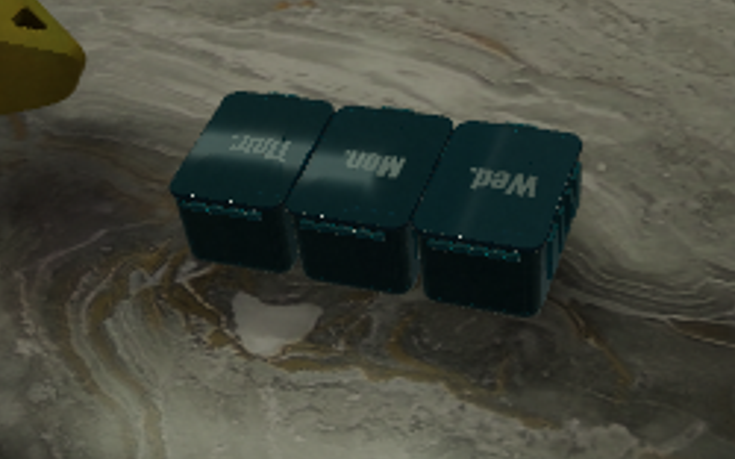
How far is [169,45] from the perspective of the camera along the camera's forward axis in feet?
1.27

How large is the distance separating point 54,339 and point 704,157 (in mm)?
159

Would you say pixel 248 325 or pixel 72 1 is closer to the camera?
pixel 248 325

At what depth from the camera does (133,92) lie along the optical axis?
37.3 centimetres

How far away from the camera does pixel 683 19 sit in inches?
14.58

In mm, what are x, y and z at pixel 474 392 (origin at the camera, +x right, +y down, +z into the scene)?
(22, 34, 283)

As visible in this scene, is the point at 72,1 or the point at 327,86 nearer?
the point at 327,86

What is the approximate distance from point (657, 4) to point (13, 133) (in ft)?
0.58

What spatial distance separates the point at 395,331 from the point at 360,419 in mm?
26

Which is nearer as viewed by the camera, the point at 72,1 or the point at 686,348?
the point at 686,348

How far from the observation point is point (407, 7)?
15.31 inches

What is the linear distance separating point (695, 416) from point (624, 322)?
28 millimetres

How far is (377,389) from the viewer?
0.29 metres

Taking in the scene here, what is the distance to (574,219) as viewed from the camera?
318 mm

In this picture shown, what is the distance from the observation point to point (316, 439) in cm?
27.7

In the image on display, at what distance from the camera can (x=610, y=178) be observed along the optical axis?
12.89 inches

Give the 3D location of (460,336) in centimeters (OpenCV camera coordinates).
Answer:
(2.0, 2.3, 29.5)
